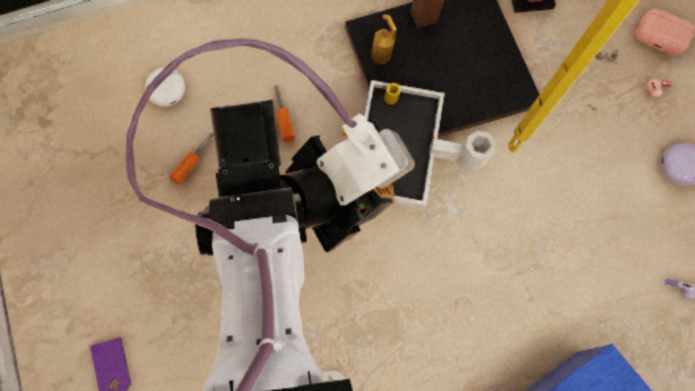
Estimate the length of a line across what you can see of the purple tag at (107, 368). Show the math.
Physical span: about 3.8 cm
Opposite edges: (94, 371), (127, 364)
Apparent span = sqrt((127 - 94)^2 + (371 - 364)^2) = 34 px
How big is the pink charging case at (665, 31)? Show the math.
Physical span: about 6.1 cm
Opposite edges: (641, 21), (689, 42)
Apparent span = sqrt((689 - 641)^2 + (42 - 21)^2) = 52 px
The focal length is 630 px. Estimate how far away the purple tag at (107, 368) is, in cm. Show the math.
Distance = focal length * physical span / apparent span = 630 * 3.8 / 34 = 70.4 cm
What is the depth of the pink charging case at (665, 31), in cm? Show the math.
Distance = focal length * physical span / apparent span = 630 * 6.1 / 52 = 73.9 cm
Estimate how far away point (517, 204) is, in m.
0.744
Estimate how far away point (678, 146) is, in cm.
73.0
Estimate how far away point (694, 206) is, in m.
0.731
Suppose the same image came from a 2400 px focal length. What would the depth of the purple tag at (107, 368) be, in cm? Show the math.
Distance = focal length * physical span / apparent span = 2400 * 3.8 / 34 = 268.2 cm
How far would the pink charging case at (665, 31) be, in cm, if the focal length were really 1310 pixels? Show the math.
Distance = focal length * physical span / apparent span = 1310 * 6.1 / 52 = 153.7 cm
